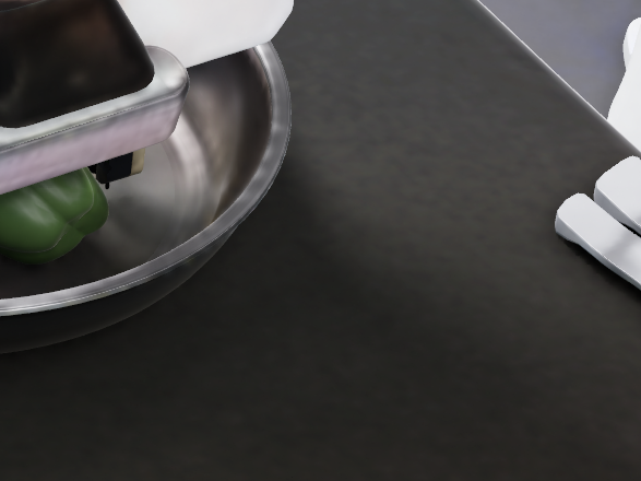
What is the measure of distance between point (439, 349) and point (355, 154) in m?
0.10

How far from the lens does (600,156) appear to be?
1356mm

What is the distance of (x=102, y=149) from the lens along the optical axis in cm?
122.3

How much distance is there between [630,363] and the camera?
1.27 meters

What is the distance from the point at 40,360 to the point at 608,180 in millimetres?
218

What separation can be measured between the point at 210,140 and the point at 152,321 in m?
0.09

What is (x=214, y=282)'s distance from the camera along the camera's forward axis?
1.28 m

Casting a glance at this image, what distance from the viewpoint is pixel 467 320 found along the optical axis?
1.28 meters

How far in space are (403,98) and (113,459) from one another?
0.23m

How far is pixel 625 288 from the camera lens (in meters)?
1.30

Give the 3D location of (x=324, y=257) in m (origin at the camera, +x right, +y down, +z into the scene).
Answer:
(0.001, 0.006, 1.295)

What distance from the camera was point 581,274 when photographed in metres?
1.30

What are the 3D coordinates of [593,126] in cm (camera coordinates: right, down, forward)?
(9.6, -4.0, 137.0)

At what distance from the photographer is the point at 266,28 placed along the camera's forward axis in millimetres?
1273

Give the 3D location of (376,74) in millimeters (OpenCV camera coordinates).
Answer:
(20, -59, 1381)

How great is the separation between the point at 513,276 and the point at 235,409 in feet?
0.40

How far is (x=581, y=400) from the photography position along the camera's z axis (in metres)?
1.25
